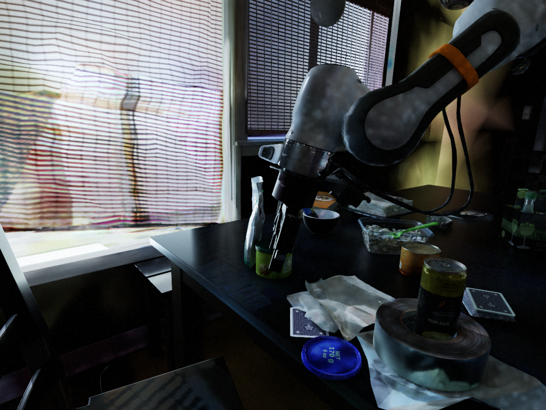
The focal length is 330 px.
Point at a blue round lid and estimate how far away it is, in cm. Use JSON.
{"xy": [318, 354], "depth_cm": 47.9}
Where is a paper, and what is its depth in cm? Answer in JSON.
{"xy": [360, 313], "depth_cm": 57.8}
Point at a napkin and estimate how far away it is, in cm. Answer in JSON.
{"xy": [313, 313], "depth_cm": 57.0}
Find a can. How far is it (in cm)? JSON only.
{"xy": [445, 288], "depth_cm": 43.9}
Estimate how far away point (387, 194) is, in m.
1.740
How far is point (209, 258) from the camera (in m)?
0.831
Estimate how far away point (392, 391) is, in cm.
41.8
